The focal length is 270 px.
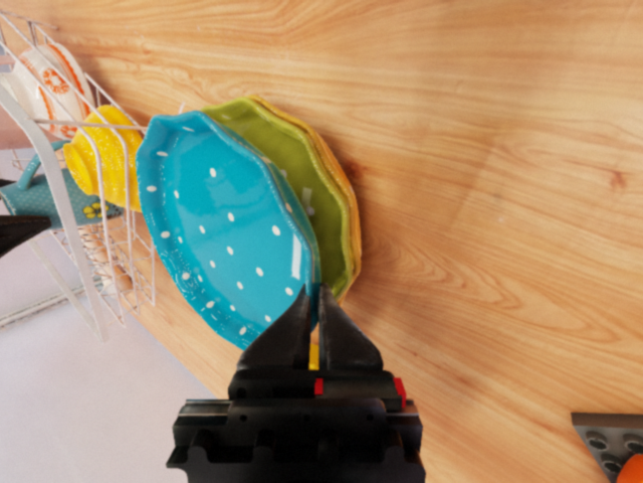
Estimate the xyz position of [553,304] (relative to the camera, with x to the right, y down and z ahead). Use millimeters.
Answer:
(131, 35, 152)

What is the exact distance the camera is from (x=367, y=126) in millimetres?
173

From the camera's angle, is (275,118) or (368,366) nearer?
(368,366)

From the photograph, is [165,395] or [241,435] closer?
[241,435]

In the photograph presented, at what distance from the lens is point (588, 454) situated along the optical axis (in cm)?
17.4

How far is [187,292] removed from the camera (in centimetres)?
27.2

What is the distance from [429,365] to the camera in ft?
0.722

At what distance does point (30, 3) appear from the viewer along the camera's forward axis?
377mm

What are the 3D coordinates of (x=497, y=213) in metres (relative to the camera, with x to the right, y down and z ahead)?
(0.098, -0.016, 0.150)

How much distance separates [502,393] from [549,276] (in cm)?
10.0

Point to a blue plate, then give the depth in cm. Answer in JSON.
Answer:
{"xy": [185, 187], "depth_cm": 21.7}

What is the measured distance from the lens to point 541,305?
0.510 ft

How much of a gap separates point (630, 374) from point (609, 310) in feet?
0.132

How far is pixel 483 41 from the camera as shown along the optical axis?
0.126 m

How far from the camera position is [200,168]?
0.640ft

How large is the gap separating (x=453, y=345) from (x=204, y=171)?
0.223 metres

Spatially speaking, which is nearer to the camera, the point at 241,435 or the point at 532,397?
the point at 241,435

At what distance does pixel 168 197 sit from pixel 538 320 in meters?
0.292
